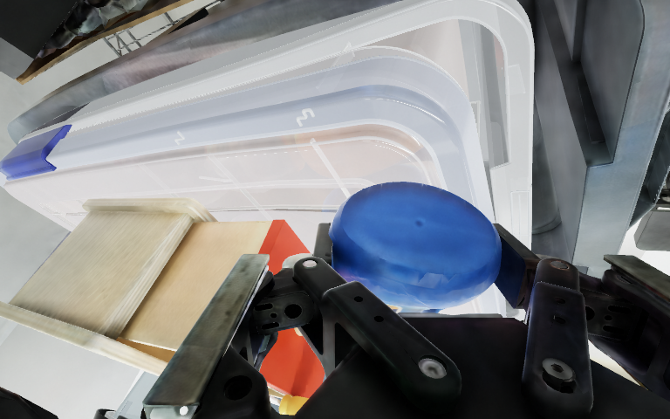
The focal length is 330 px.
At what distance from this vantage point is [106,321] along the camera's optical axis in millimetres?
200

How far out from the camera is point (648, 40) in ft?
0.487

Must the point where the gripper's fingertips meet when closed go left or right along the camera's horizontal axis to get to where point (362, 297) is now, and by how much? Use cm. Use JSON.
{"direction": "left", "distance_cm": 2.8}

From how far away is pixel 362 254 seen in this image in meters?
0.126

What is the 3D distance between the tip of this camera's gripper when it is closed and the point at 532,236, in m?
0.370

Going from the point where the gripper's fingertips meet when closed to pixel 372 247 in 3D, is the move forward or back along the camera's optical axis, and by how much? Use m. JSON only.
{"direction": "back", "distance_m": 0.043}

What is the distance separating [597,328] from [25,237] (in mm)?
1275

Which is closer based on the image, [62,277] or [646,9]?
[646,9]

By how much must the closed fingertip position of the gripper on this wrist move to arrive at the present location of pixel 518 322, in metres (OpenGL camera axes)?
(0.015, -0.018, 0.077)

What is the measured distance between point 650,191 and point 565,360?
34.2cm

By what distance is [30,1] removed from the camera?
239 mm

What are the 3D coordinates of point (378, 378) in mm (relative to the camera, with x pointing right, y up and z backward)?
(10, -38, -75)

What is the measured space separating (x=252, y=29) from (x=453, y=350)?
20.3 cm

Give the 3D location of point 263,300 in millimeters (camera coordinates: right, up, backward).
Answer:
(-23, -30, -108)

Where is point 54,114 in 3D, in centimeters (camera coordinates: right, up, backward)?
(-29.3, 9.9, -34.6)

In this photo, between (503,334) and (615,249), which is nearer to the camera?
(503,334)

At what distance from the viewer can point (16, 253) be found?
0.923 metres

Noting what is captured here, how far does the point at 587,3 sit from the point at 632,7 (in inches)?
3.90

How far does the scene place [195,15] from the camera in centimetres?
40.7

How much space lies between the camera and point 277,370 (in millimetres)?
203

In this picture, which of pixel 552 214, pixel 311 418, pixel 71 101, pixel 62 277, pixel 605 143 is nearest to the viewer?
pixel 311 418

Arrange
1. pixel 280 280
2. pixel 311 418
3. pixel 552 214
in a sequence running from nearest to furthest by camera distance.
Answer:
1. pixel 311 418
2. pixel 280 280
3. pixel 552 214

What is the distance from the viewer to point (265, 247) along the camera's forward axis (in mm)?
205

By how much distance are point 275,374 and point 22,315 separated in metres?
0.179

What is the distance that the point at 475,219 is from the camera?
0.134 meters

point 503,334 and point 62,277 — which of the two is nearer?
point 503,334

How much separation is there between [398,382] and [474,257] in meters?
0.070
